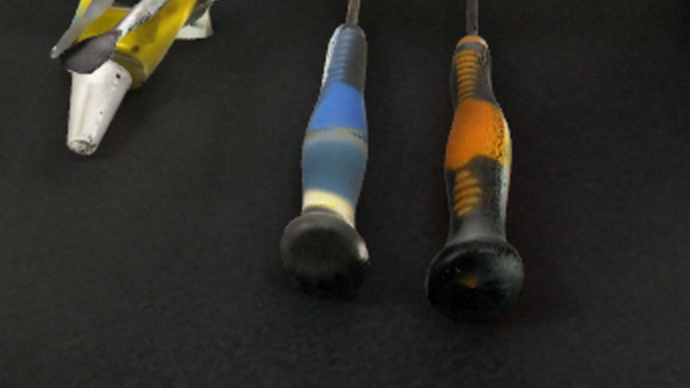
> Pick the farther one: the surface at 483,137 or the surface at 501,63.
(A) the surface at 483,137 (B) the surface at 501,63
(B) the surface at 501,63
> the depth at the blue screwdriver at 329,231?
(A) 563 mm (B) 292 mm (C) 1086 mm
(B) 292 mm
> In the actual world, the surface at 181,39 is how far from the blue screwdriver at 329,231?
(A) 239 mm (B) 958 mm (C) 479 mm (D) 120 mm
(D) 120 mm
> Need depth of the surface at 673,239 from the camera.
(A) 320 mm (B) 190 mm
(A) 320 mm
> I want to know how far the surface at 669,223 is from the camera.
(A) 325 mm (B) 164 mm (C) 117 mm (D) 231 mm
(A) 325 mm
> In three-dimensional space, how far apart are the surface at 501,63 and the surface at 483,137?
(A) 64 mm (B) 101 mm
(A) 64 mm
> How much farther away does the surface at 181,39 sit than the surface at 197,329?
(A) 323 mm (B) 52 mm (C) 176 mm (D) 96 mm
(D) 96 mm
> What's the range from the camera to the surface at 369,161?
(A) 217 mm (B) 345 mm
(B) 345 mm
